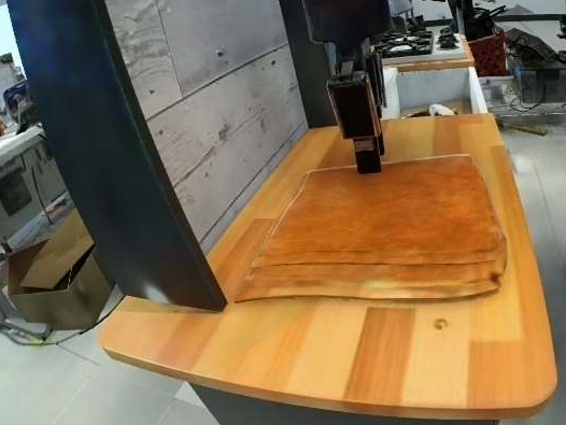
farther of the spot at <58, 245> and the stove at <434, 50>:
The spot at <58, 245>
farther of the spot at <287, 208> and the orange cloth at <373, 230>:
The spot at <287, 208>
farther of the spot at <408, 352> and the spot at <430, 200>:
The spot at <430, 200>
farther of the spot at <58, 114> and the spot at <349, 24>:
The spot at <349, 24>
the spot at <480, 132> camera range:
40.1 centimetres
range the stove at <434, 50> to the orange cloth at <373, 230>:
67.3 centimetres
